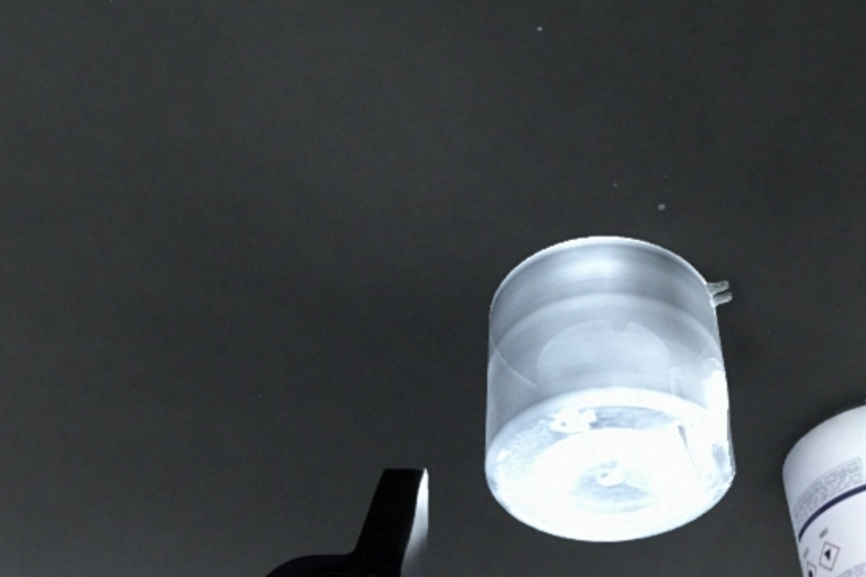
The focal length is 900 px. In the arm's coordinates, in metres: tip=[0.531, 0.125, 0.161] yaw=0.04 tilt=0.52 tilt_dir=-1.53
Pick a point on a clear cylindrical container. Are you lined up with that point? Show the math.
Clear cylindrical container: pixel (596, 365)
Going straight down, the gripper lands at: (635, 233)
Gap right in the image ~ -0.011 m
Gap up in the image ~ -0.003 m
Image right, in the arm's axes = (cos(yaw), sin(yaw)) = (cos(0.04), sin(0.04)) = (0.999, 0.040)
Image up, in the arm's axes = (-sin(yaw), cos(yaw)) = (-0.040, 0.999)
Move = gap right * image right + gap up * image up = -0.011 * (0.999, 0.040) + (-0.003) * (-0.040, 0.999) = (-0.011, -0.003) m
Target = tip + move = (0.531, 0.125) + (-0.011, -0.003) = (0.520, 0.122) m
Distance to move = sqrt((-0.011)**2 + (-0.003)**2) = 0.011 m
Lined up (within 0.02 m)? 0.011 < 0.02, so yes
